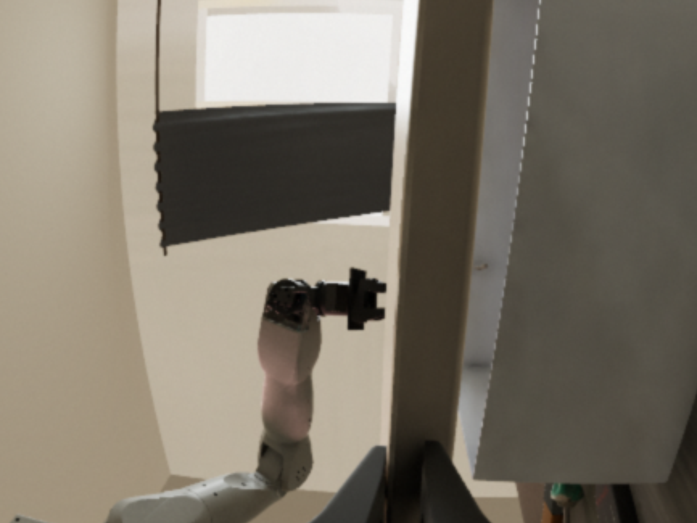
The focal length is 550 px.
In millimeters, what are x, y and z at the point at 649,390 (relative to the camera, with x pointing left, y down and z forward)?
(-147, 64, 237)

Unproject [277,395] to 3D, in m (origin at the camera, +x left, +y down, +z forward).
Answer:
(0.137, 0.249, 1.013)

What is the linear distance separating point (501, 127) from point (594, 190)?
140mm

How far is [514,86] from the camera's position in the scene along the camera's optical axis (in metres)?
0.33

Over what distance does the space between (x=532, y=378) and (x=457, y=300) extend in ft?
0.54

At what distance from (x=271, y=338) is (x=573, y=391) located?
2.536ft

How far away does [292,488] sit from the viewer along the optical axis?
1129 mm

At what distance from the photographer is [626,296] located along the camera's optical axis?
0.23 m

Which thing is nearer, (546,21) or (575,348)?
(546,21)

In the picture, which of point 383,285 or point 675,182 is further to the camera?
point 383,285

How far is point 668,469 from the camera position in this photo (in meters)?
0.25

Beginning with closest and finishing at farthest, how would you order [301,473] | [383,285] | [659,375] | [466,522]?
[466,522]
[659,375]
[383,285]
[301,473]

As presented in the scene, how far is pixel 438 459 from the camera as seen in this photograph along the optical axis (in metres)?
0.09

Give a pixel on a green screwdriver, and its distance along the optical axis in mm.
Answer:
[572,496], 390 mm

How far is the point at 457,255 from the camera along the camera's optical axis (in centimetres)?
9.8

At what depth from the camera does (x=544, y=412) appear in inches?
9.83

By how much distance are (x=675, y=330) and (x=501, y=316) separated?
0.09m

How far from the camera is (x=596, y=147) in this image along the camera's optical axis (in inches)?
8.30
